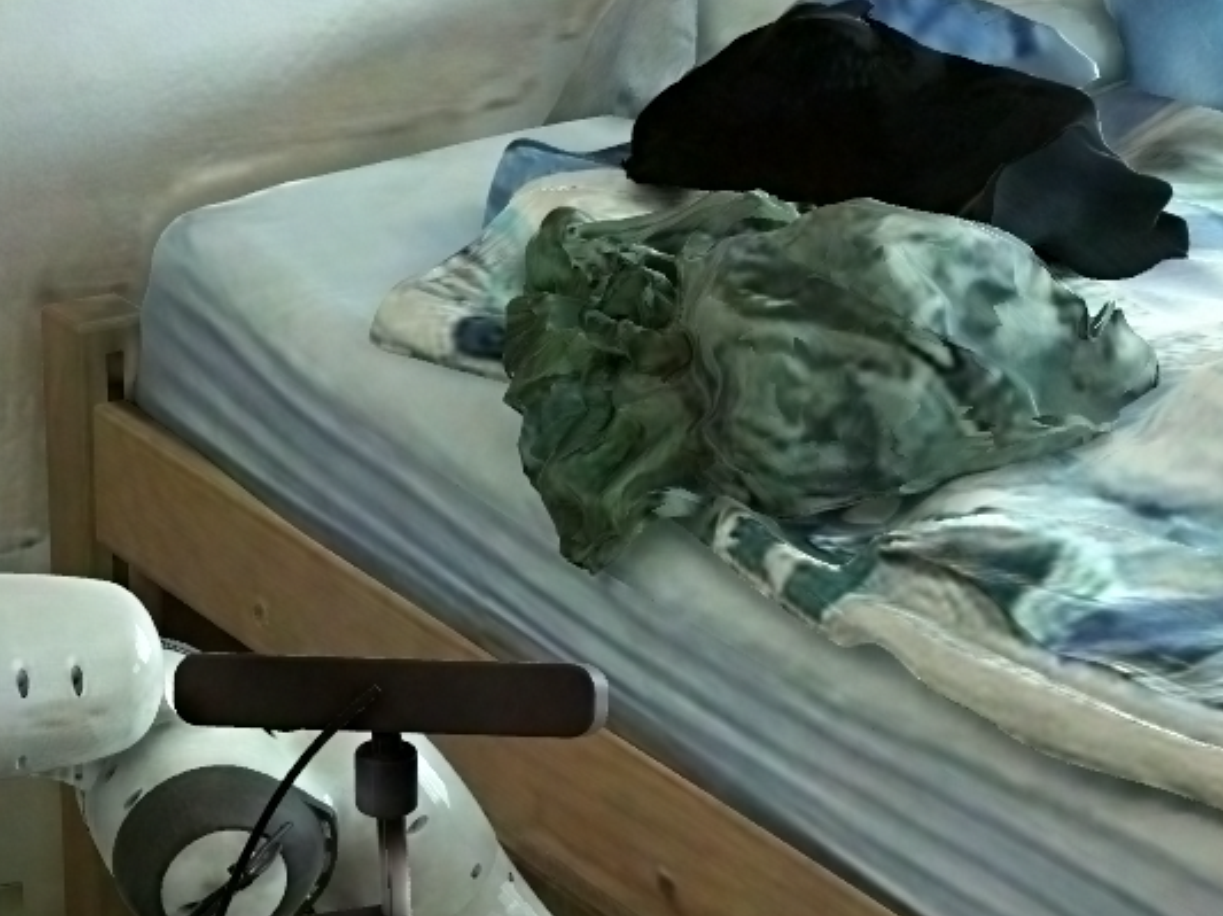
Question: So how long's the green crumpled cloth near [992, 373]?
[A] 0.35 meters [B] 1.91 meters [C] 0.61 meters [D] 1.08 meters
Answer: [A]

